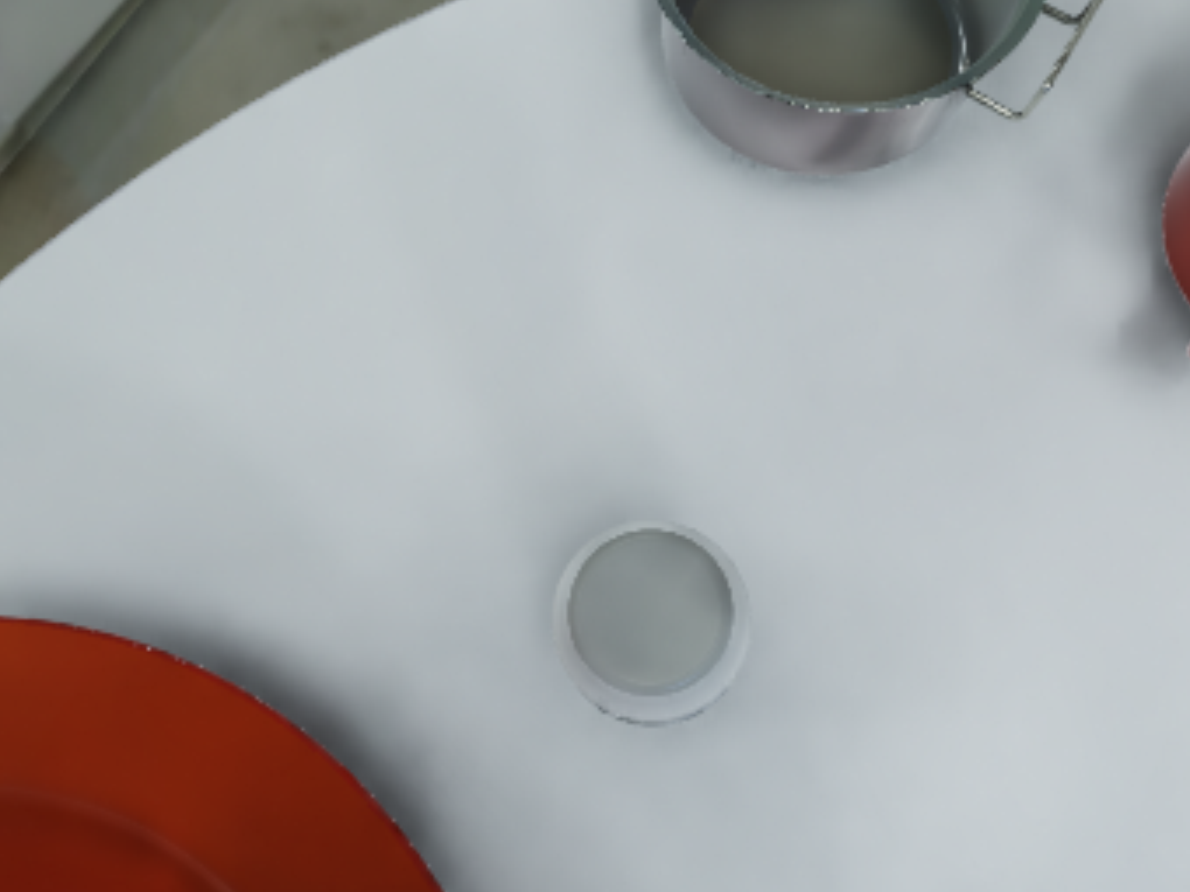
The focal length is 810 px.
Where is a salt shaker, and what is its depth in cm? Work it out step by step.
Position in the image: (642, 659)
Opposite edges: (553, 624), (751, 624)
Size in the image = 751 - 553 = 198 px
Physical size ≈ 3.5 cm
Distance from the camera = focal length × physical size / size in the image = 810 × 3.5 / 198 = 14.3 cm
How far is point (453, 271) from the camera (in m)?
0.225
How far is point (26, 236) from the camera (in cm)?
106.8
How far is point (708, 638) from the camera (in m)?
0.131
